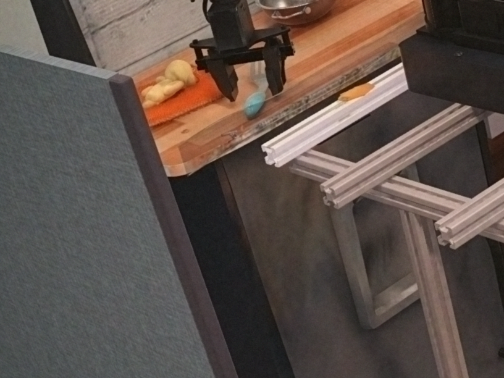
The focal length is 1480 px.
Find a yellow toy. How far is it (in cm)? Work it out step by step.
Position in the image: (165, 86)
Opposite edges: (142, 95), (191, 69)
Span in the image = sqrt((191 - 142)**2 + (95 - 69)**2) = 55 px
Physical span ~ 5.8 cm
Distance = focal length * physical span / span in the image = 1480 * 5.8 / 55 = 156.1 cm
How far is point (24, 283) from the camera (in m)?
1.530
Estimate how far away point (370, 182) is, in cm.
127.1
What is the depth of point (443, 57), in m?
1.323
